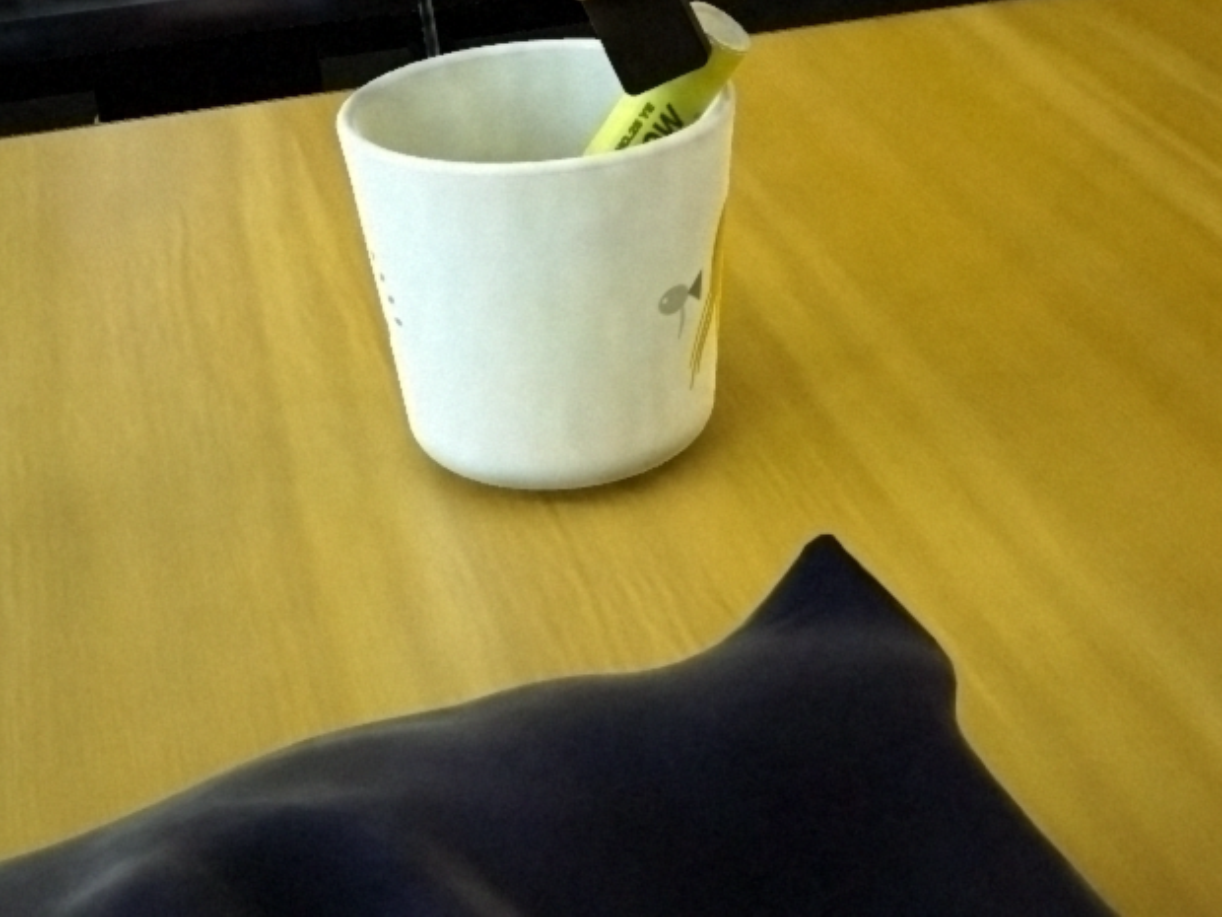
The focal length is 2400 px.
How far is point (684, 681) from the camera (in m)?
0.38
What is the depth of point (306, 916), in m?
0.32
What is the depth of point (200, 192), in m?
0.79
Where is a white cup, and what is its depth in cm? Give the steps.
Location: (600, 288)
Edge pixels: (371, 264), (722, 264)
Size in pixels = 722 - 371 = 351 px
Actual size ≈ 8.4 cm
Distance from the camera = focal length × actual size / size in pixels = 2400 × 8.4 / 351 = 57.4 cm
